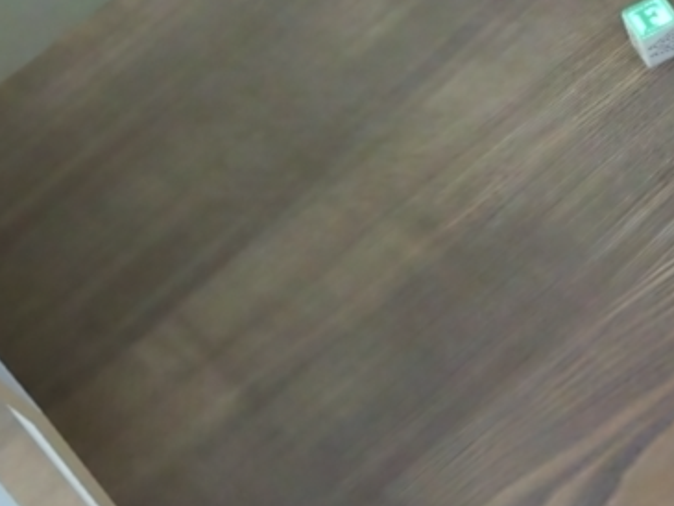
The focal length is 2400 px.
Operator: What's the distance from my viewpoint to the green topped cube near <661, 30> (metres)? A rough figure will do. Number only.
Robot: 1.6
Operator: Tell me whether the surface at <19, 397> is closer to the camera than the surface at <580, 455>. Answer yes or no.
Robot: Yes.
Operator: What's the camera's distance to the surface at <608, 154> (metres)? A rough figure will do. Number only.
Robot: 1.6
Operator: Distance between the green topped cube near <661, 30> and the surface at <344, 482> please
(Unit: metres) A rough figure will do. Number only.
Robot: 0.4
